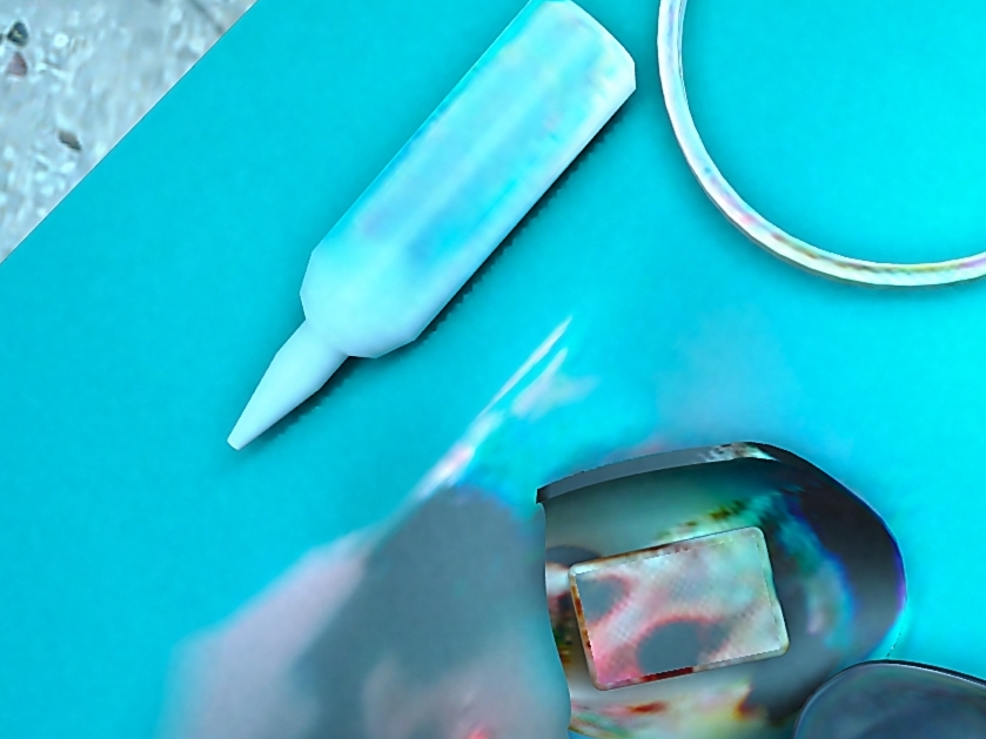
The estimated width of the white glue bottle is 24 millimetres.
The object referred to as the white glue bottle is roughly 98 millimetres long.
